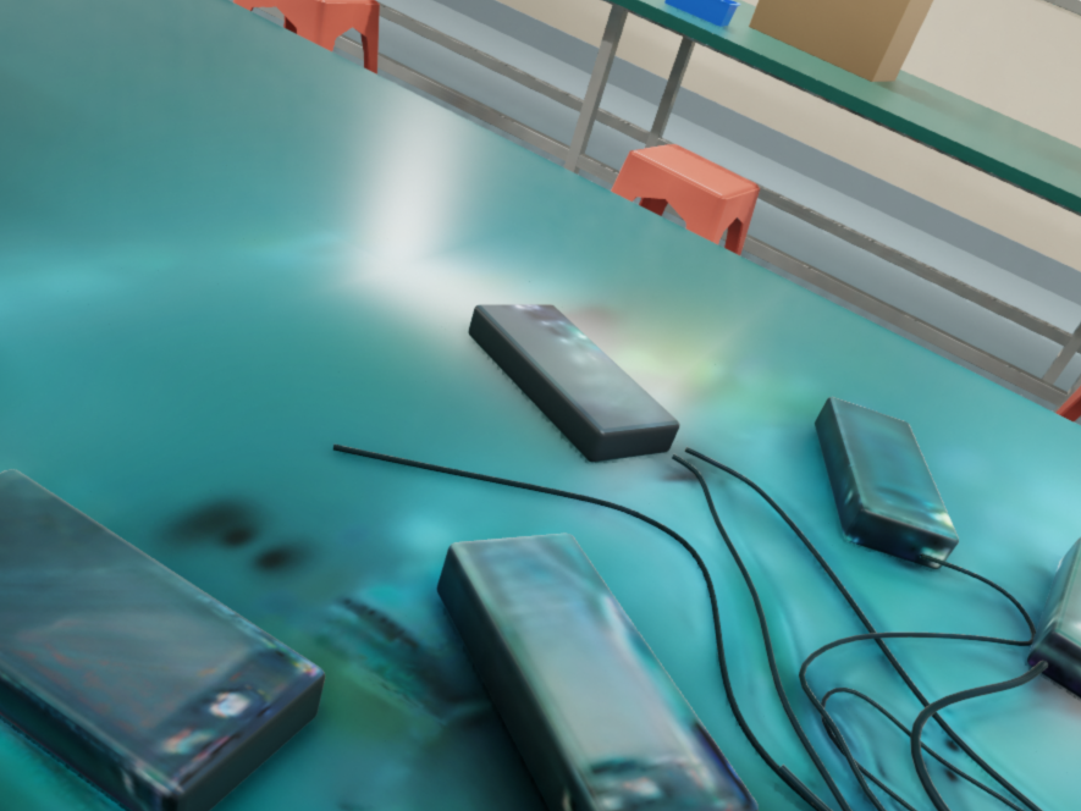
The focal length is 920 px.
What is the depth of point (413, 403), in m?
0.53
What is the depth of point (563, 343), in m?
0.60
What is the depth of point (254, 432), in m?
0.46
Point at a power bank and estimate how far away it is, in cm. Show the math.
Position in the image: (516, 597)
Endpoints: (513, 738), (660, 662)
Size in the image = √((660 - 513)² + (738 - 662)²) = 165 px
Actual size ≈ 6.8 cm
Distance from the camera = focal length × actual size / size in the image = 920 × 6.8 / 165 = 37.9 cm
